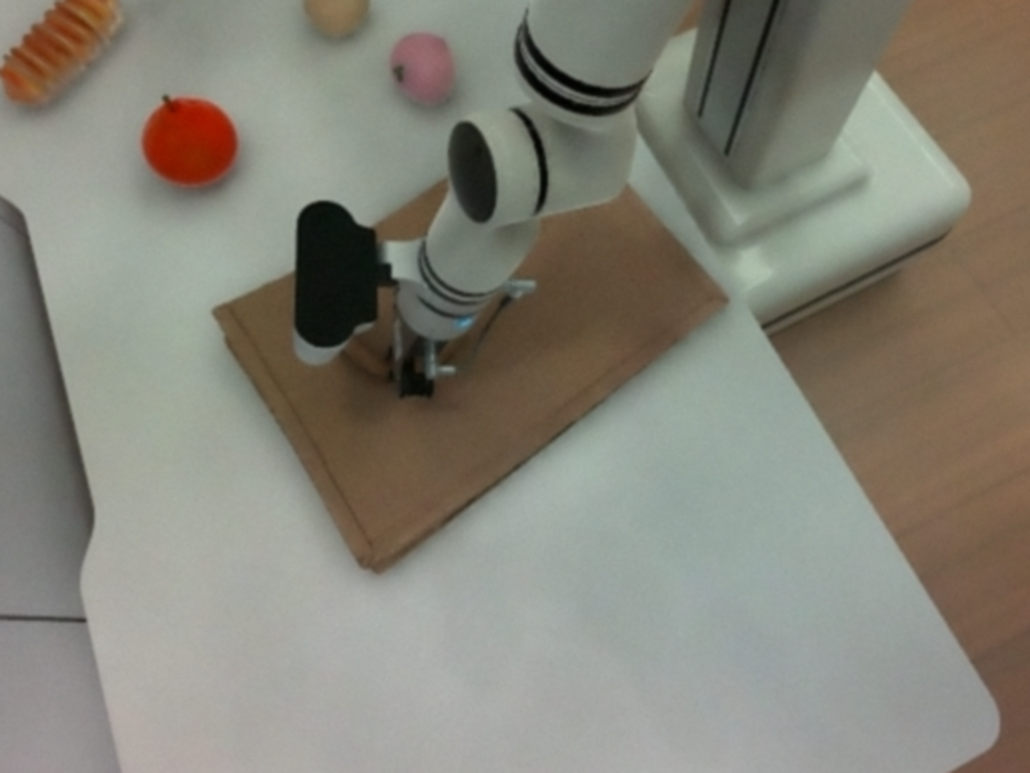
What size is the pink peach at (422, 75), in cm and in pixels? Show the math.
Actual span ≈ 6.7 cm
Edges: (422, 32), (422, 102)
Span in pixels = 102 - 32 = 70 px
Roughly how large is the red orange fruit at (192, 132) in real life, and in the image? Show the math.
Actual span ≈ 8.3 cm
Edges: (179, 184), (201, 98)
Span in pixels = sqrt((201 - 179)^2 + (184 - 98)^2) = 89 px
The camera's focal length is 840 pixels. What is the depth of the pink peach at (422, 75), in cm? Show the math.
Distance from the camera = focal length * actual span / span in pixels = 840 * 6.7 / 70 = 80.4 cm
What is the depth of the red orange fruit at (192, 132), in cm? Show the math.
Distance from the camera = focal length * actual span / span in pixels = 840 * 8.3 / 89 = 78.3 cm
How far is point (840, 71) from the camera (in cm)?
102.2
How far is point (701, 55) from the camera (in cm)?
116.9
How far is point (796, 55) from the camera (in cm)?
95.1
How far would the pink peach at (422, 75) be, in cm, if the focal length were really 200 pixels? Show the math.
Distance from the camera = focal length * actual span / span in pixels = 200 * 6.7 / 70 = 19.1 cm
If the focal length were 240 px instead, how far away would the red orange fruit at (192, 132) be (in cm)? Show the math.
Distance from the camera = focal length * actual span / span in pixels = 240 * 8.3 / 89 = 22.4 cm
